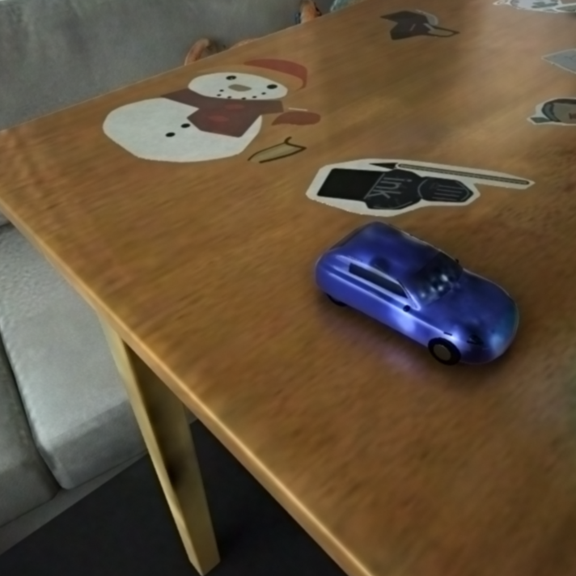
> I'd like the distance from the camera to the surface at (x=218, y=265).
Roughly 0.222 meters.
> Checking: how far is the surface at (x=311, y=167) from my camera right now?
Roughly 0.273 meters.
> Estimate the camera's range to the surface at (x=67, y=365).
Roughly 0.893 meters.
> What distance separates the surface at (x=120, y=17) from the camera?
Roughly 1.113 meters.
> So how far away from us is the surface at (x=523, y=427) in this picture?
Roughly 0.161 meters.
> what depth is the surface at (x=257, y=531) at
Roughly 0.666 meters.
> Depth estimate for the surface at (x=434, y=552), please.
Roughly 0.137 meters.
